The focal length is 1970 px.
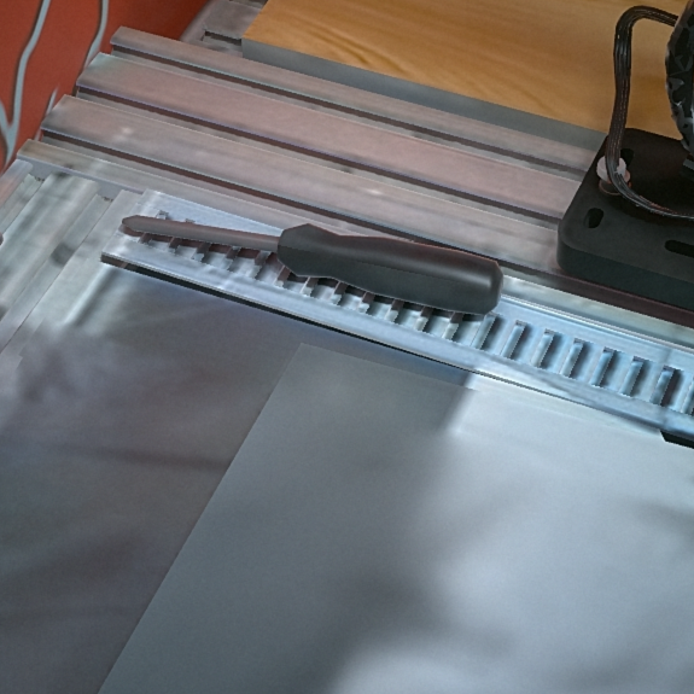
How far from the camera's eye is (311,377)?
2.256 ft

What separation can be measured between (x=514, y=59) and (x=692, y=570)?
0.263 metres

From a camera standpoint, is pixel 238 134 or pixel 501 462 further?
pixel 238 134

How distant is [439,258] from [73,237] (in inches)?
5.90

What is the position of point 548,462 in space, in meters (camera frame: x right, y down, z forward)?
(0.068, 0.039, 0.661)

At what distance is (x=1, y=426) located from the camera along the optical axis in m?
0.681

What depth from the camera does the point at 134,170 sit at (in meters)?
0.768

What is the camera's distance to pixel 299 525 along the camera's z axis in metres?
0.644

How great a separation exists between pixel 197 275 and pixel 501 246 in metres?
0.114

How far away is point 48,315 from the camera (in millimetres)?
716

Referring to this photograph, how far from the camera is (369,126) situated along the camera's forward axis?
0.787 metres

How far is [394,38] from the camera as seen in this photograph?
2.686ft

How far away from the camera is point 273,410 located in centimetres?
67.7

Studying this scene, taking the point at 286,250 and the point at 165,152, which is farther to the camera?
the point at 165,152

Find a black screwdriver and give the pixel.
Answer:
(371, 266)

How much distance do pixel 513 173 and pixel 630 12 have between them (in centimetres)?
8.0

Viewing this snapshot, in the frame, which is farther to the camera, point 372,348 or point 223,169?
point 223,169

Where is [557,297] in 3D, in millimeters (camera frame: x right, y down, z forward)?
(77, -18, 720)
